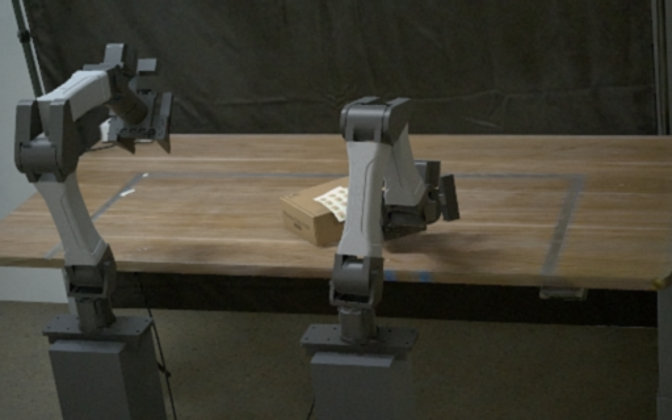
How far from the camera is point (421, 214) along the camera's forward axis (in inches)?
100.96

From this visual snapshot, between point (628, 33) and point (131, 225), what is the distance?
3.929ft

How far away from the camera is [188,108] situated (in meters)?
3.56

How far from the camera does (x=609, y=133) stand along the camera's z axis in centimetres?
326.0

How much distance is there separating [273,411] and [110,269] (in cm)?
150.8

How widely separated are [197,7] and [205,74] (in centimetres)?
17.7

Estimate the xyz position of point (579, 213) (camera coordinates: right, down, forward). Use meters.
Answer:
(0.495, 0.007, 2.834)

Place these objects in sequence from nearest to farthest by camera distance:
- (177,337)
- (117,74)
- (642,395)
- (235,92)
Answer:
(117,74)
(235,92)
(642,395)
(177,337)

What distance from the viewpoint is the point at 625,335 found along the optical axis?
4.13 m

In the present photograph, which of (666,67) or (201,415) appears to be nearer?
(666,67)

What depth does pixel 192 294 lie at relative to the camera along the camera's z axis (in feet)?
12.23

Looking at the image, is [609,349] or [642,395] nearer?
[642,395]

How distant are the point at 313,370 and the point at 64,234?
500 mm

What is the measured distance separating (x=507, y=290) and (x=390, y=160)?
42.11 inches

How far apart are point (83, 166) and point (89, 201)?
0.810 ft

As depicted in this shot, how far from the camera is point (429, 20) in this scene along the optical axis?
10.691ft

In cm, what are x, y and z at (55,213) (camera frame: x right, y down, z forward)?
(-48.7, 0.6, 242.3)

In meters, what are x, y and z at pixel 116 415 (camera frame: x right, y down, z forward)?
(-0.402, 0.375, 2.548)

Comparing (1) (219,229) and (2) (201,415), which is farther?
(2) (201,415)

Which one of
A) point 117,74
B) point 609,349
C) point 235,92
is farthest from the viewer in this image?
point 609,349

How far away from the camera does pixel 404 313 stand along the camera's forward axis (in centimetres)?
356.8

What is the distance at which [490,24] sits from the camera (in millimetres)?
3232

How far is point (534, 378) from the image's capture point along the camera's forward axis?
3.95m
